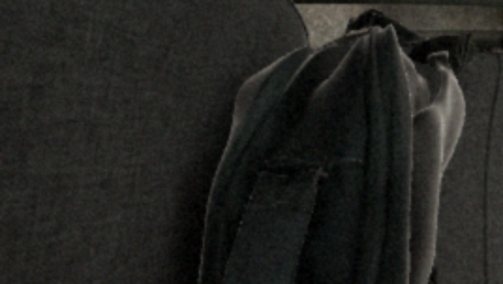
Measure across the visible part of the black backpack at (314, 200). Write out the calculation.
Physical size ≈ 12.9 cm
Edges: (210, 195), (437, 206)
Apparent size = sqrt((437 - 210)^2 + (206 - 195)^2) = 227 px
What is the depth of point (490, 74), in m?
0.520
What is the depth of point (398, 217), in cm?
15.5
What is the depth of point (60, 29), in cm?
13.1
